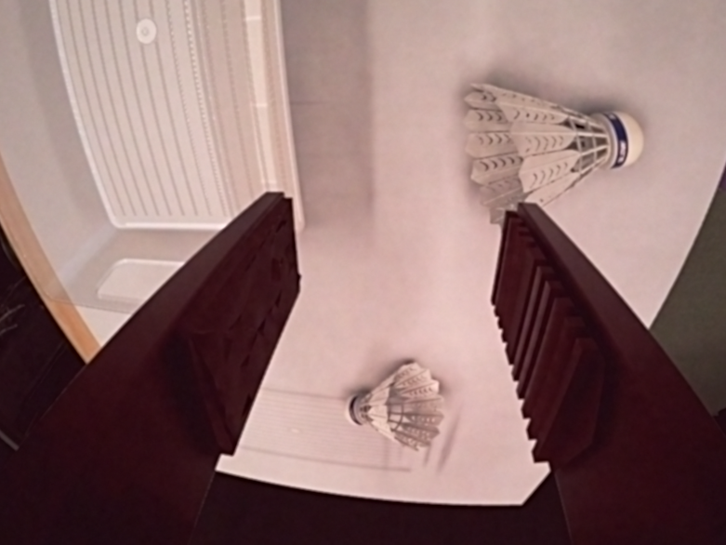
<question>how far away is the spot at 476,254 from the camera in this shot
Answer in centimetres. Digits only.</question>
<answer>21.8</answer>
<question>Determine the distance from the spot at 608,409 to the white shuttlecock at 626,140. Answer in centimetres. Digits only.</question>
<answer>15.0</answer>
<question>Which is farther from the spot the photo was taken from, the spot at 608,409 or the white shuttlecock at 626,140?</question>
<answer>white shuttlecock at 626,140</answer>
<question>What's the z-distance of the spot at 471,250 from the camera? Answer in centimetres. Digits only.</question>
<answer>21.7</answer>
